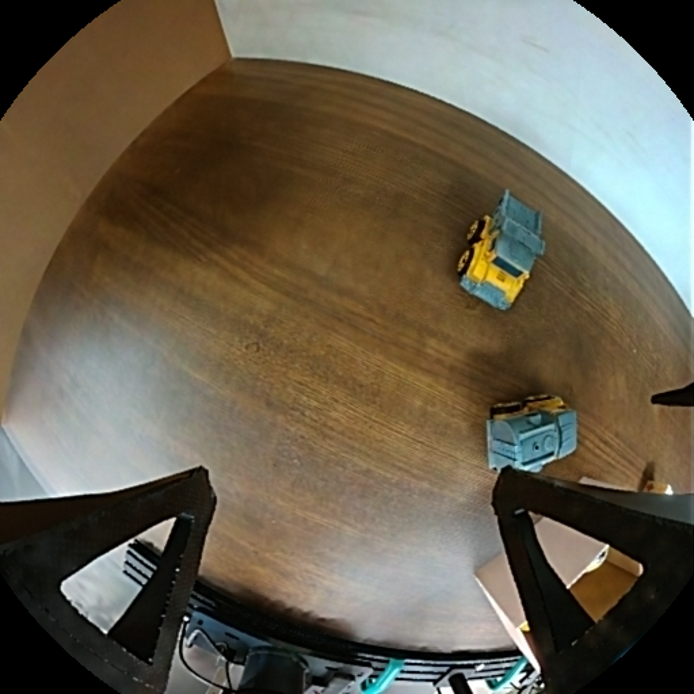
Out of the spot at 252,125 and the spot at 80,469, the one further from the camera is the spot at 252,125.
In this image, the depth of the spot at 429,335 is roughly 261 mm.
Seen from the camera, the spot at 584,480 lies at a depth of 237 mm.
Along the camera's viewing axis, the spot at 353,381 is 252 mm out.
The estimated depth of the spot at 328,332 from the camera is 257 mm.
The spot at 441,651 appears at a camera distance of 204 mm.
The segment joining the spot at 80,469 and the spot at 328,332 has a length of 355 mm.
